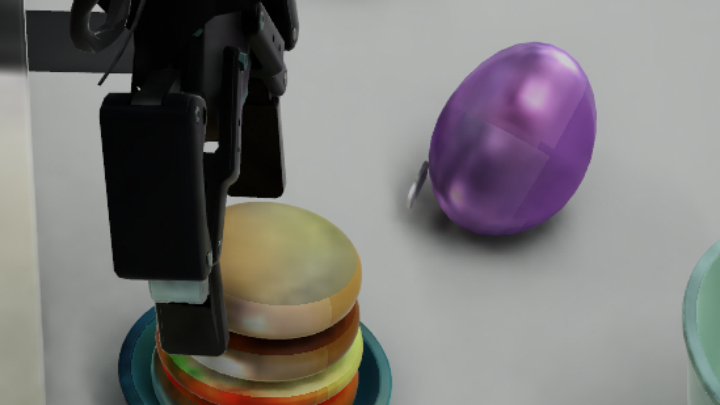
What's the camera depth reading for the purple toy fruit at x=483, y=157? A rough figure will do. Use a full sentence.
Answer:
The purple toy fruit at x=483, y=157 appears at a camera distance of 38 inches.
Nearer to camera: the spot at pixel x=531, y=324, or the spot at pixel x=708, y=1? Use a full sentence.
Answer:
Of the spot at pixel x=531, y=324 and the spot at pixel x=708, y=1, the lower depth value goes to the spot at pixel x=531, y=324.
Estimate the distance from the camera to the spot at pixel x=266, y=261. A rough figure will do. Use a full sentence.
Answer:
Relative to the camera, the spot at pixel x=266, y=261 sits at a depth of 34 inches.
Determine the distance from the purple toy fruit at x=483, y=157 to the spot at pixel x=488, y=368. A rough figure will do. Use a full sentence.
Answer:
Measured in 3D, the distance from the purple toy fruit at x=483, y=157 to the spot at pixel x=488, y=368 is 3 inches.
How far off is the spot at pixel x=531, y=324 from the spot at pixel x=266, y=261? A rough figure will do. Use a full sentence.
Answer:
The actual distance between the spot at pixel x=266, y=261 and the spot at pixel x=531, y=324 is close to 6 inches.
Measure the straight-line distance from the spot at pixel x=394, y=214 to the spot at pixel x=708, y=1. A rough figure will do. Use a full sentence.
Answer:
Measured point to point, the spot at pixel x=394, y=214 and the spot at pixel x=708, y=1 are 9 inches apart.
